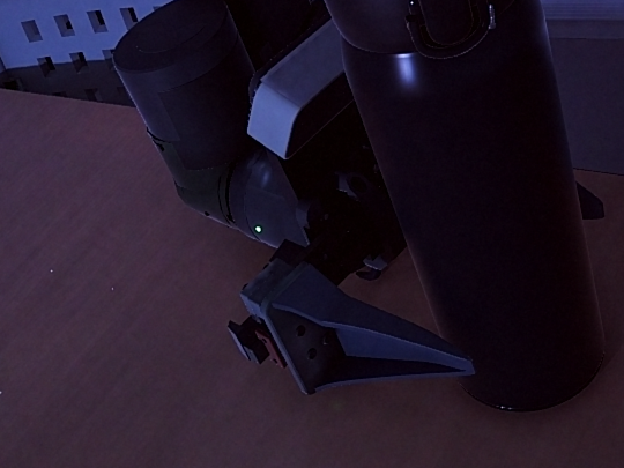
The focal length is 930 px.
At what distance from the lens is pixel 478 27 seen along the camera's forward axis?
269mm

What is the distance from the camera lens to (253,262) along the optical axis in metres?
0.518

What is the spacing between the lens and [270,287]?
1.268 feet

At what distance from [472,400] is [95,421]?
7.56 inches

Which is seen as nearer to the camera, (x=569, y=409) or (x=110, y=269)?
(x=569, y=409)

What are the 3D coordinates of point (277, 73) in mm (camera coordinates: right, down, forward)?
(-13, -62, 361)

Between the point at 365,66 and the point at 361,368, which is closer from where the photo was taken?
the point at 365,66

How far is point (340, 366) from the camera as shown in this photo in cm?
41.0

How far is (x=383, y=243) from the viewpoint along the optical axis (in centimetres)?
42.7

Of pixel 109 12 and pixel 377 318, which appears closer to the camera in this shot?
pixel 377 318

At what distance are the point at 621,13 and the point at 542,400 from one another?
32.8 centimetres

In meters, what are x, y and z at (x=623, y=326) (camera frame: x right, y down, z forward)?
(0.134, 0.040, 0.408)

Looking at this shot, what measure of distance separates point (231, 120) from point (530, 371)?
181 mm

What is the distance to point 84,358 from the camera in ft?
1.663

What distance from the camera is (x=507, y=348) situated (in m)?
0.364

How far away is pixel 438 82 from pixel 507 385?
0.491 feet

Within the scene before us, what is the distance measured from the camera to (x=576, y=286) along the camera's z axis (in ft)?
1.169
